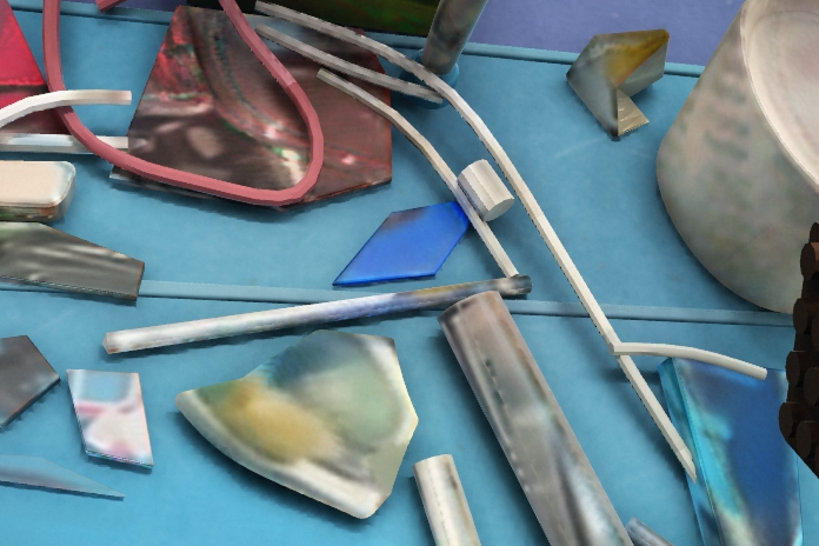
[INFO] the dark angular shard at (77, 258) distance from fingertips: 0.179 metres
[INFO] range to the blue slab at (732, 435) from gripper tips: 0.202 metres
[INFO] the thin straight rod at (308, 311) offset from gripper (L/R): 0.015 metres left
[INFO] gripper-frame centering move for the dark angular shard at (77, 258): 0.074 metres left / 0.040 metres down
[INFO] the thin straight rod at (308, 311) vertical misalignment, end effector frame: 0.055 metres down
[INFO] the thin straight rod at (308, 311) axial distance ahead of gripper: 0.159 metres
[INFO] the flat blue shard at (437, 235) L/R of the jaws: Right
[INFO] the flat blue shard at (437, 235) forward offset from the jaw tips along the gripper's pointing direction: 0.186 metres
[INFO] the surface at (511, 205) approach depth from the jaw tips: 0.188 metres
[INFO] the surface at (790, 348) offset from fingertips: 0.125 metres right / 0.076 metres down / 0.187 metres forward
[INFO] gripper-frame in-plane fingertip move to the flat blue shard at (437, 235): 0.020 metres right / 0.041 metres down
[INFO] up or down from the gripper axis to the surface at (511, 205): Down
